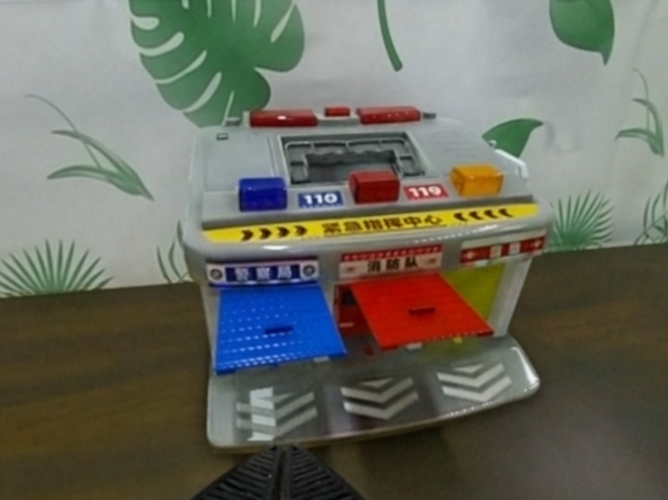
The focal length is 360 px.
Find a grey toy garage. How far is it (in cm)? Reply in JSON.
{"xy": [267, 276], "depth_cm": 19.3}
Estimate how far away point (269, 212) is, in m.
0.21
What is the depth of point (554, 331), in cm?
31.3
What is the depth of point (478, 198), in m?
0.23
